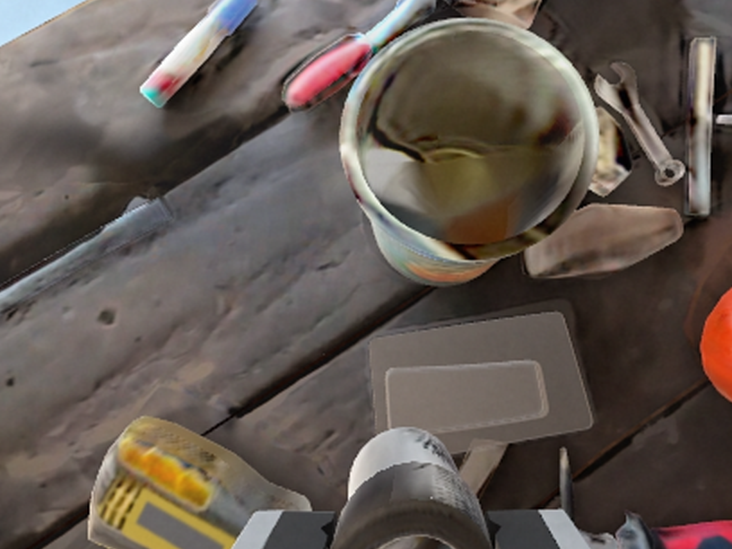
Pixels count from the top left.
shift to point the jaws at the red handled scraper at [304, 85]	0.071 m left / 0.184 m up
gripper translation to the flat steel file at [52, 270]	0.245 m left / 0.056 m up / 0.224 m forward
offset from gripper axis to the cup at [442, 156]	0.025 m right / 0.139 m up
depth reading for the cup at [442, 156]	0.317 m
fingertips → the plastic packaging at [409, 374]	0.200 m
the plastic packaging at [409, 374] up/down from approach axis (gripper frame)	0.012 m down
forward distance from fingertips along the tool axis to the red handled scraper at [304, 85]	0.221 m
